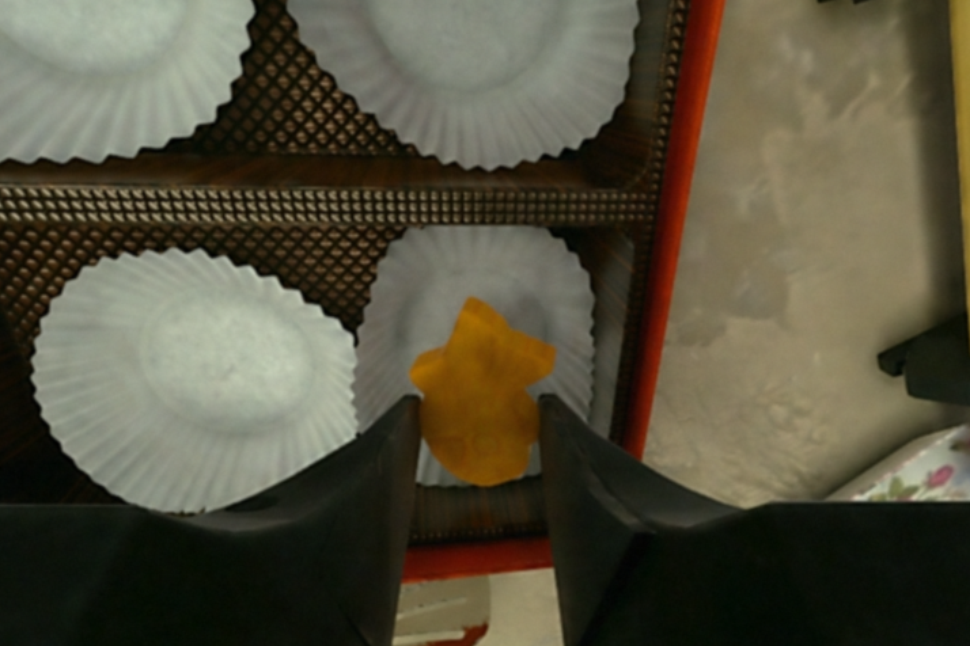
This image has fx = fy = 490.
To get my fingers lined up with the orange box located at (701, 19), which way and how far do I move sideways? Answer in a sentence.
The side-to-side move that centers the gripper on the orange box located at (701, 19) is 0.048m right.
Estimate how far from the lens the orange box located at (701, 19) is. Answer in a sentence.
Seen from the camera, the orange box located at (701, 19) lies at a depth of 0.098m.
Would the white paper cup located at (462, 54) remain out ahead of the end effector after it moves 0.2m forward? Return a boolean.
False
